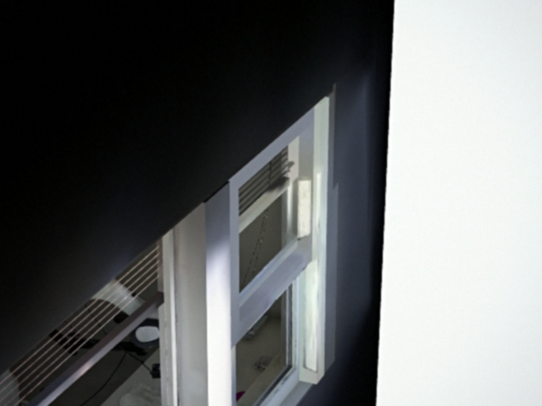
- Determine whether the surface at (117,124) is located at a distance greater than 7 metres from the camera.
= No.
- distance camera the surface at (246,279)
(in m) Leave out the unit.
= 4.94
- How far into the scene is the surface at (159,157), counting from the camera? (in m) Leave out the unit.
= 3.19
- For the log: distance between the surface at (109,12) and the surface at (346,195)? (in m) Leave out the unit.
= 1.64
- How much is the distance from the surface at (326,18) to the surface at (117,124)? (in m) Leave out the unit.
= 1.16
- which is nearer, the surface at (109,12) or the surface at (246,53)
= surface at (109,12)
